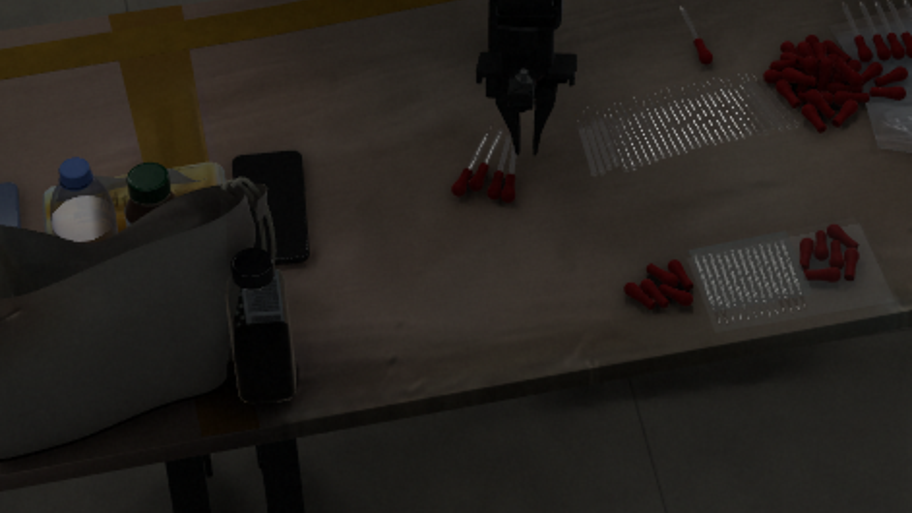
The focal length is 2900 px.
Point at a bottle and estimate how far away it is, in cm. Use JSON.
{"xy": [258, 316], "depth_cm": 278.5}
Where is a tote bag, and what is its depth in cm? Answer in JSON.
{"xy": [142, 322], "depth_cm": 279.7}
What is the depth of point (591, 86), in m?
3.18
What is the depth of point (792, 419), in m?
3.76
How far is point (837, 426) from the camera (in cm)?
374.8
